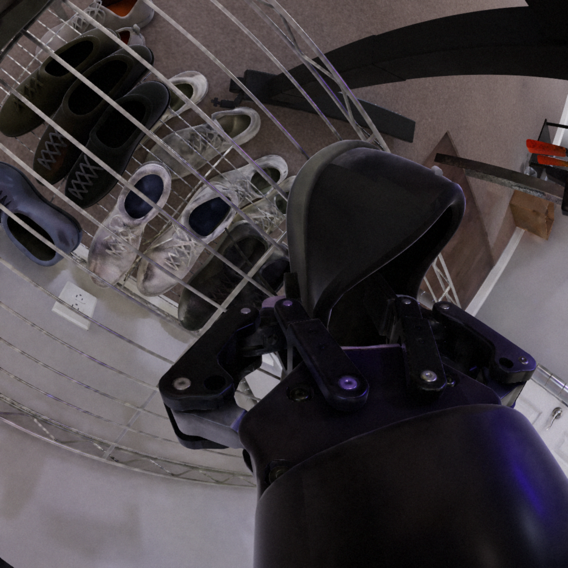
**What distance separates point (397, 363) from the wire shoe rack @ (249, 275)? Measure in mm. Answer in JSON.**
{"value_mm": 138}

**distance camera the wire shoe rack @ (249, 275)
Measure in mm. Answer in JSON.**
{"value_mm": 208}

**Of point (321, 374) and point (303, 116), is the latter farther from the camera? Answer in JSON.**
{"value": true}

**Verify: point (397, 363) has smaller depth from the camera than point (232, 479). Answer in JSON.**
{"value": true}

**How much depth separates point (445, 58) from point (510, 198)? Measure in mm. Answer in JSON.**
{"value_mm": 1192}

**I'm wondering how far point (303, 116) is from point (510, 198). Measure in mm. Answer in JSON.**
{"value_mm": 1581}

